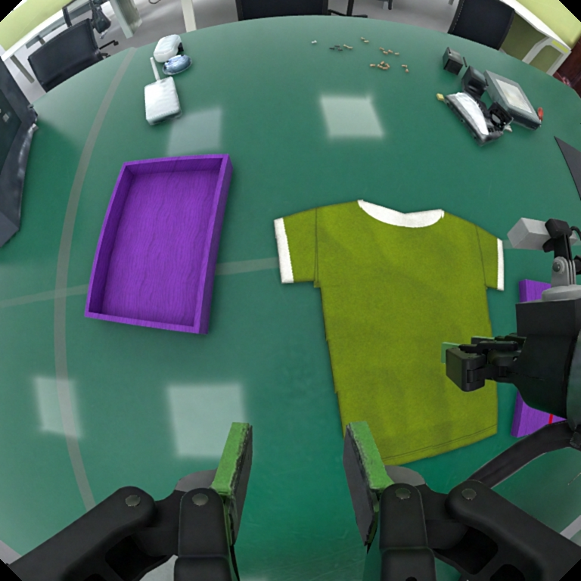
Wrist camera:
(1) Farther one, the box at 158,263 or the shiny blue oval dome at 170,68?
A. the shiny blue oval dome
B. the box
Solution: A.
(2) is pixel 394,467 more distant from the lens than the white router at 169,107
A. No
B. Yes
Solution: A.
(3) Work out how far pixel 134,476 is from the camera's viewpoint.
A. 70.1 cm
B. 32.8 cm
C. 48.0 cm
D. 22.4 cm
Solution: B.
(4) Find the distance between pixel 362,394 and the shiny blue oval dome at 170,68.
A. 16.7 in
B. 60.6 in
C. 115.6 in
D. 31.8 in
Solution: D.
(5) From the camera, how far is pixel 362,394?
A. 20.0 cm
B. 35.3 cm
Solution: B.
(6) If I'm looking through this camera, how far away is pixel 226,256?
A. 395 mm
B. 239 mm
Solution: A.
